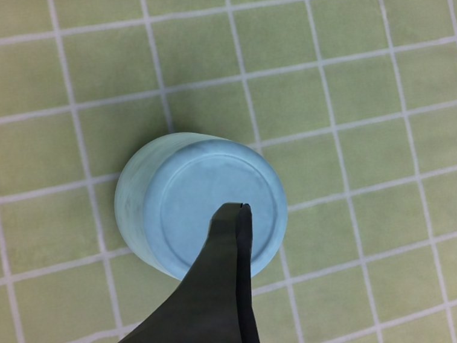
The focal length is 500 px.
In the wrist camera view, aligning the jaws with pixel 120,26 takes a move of 4.0 inches to the left and 0.6 inches up.
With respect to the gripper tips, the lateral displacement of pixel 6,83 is 6.1 inches to the left.
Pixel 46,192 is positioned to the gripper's left.
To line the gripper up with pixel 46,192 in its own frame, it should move 5.3 inches to the left and 2.4 inches down.
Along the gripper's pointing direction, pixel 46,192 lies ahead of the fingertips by 4.8 inches.
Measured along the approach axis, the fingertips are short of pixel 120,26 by 6.7 inches.
